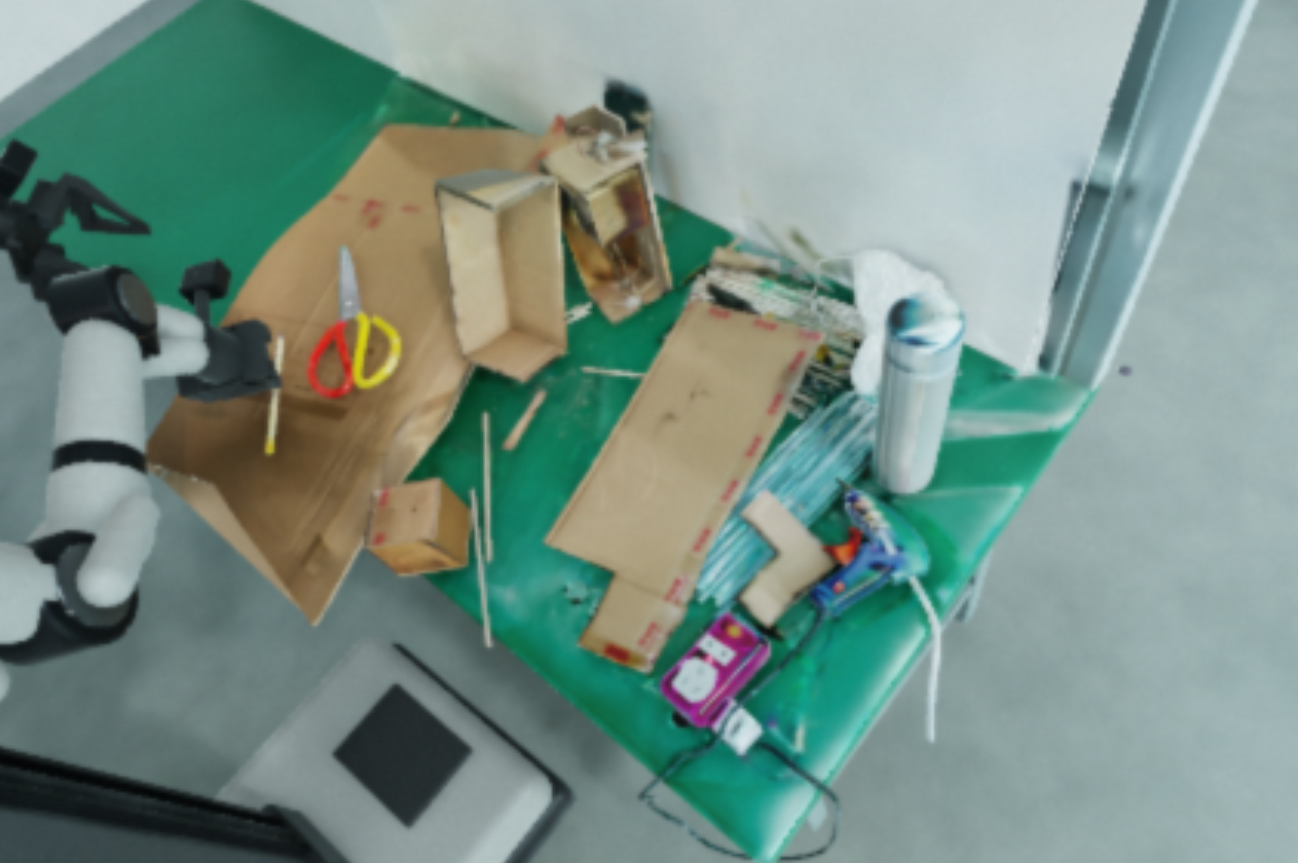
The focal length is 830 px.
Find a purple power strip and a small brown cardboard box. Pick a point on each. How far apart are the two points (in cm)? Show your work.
Purple power strip: at (729, 651), depth ~ 77.6 cm
Small brown cardboard box: at (408, 534), depth ~ 85.2 cm
Offset in the image plane ~ 34.5 cm
Depth offset = 85.2 - 77.6 = 7.6 cm
Straight-line distance = sqrt(offset in the image plane**2 + depth offset**2) = sqrt(34.5**2 + 7.6**2) = 35.3 cm
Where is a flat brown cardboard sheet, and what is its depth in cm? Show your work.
Position in the image: (729, 386)
Edge pixels: (579, 647), (747, 315)
Span in pixels = sqrt((747 - 579)**2 + (647 - 315)**2) = 372 px
Real span ~ 42.3 cm
Depth = focal length * real span / span in pixels = 830 * 42.3 / 372 = 94.4 cm
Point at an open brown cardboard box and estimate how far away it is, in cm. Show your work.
Position in the image: (513, 248)
Edge pixels: (494, 169), (515, 378)
Span in pixels = sqrt((515 - 494)**2 + (378 - 169)**2) = 210 px
Real span ~ 22.7 cm
Depth = focal length * real span / span in pixels = 830 * 22.7 / 210 = 89.7 cm
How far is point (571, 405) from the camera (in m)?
0.989
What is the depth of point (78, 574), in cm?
59.5
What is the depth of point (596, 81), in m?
1.033
